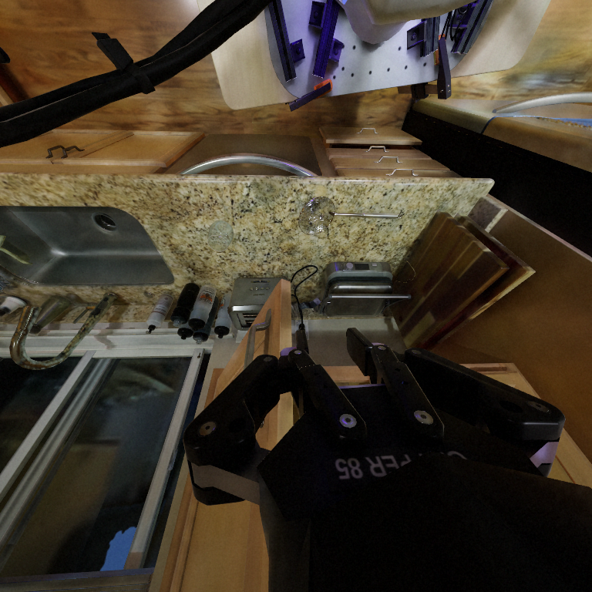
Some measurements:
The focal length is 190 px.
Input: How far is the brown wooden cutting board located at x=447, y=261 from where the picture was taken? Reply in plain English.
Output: The brown wooden cutting board located at x=447, y=261 sits about 66.7 cm away.
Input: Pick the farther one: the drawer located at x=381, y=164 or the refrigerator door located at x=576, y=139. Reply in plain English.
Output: I think the drawer.
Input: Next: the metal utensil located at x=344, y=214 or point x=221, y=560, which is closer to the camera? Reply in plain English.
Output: Pretty sure it's point x=221, y=560.
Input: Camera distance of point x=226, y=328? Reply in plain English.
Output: I'd say 88.8 cm.
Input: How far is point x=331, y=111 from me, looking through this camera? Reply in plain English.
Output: I'd say 115.6 cm.
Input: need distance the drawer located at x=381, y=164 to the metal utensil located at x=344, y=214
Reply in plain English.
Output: It comes to 33.6 cm.
